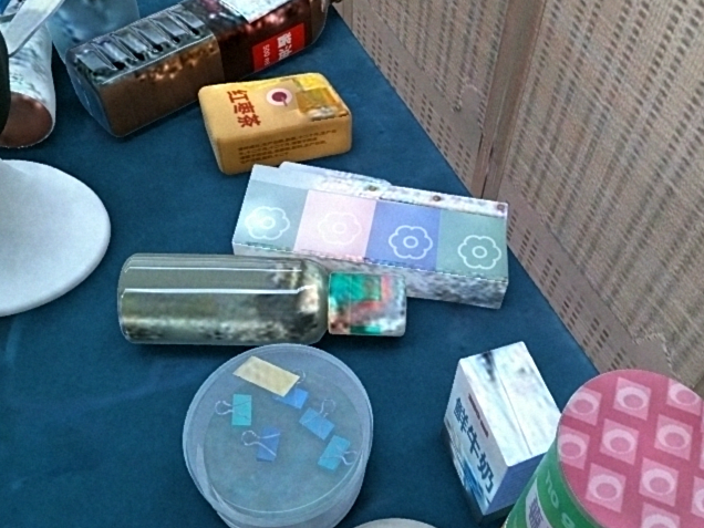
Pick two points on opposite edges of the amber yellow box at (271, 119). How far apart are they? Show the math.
Real size ≈ 11.1 cm
Opposite edges: (207, 132), (346, 105)
Size in the image = sqrt((346 - 207)^2 + (132 - 105)^2) = 142 px
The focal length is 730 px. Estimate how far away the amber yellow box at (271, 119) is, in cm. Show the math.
Distance from the camera = focal length * real size / size in the image = 730 * 11.1 / 142 = 57.1 cm
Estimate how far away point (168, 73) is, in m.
0.591
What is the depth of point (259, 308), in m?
0.466
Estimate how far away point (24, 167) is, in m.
0.562
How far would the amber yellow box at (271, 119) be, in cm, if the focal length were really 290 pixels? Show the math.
Distance from the camera = focal length * real size / size in the image = 290 * 11.1 / 142 = 22.7 cm
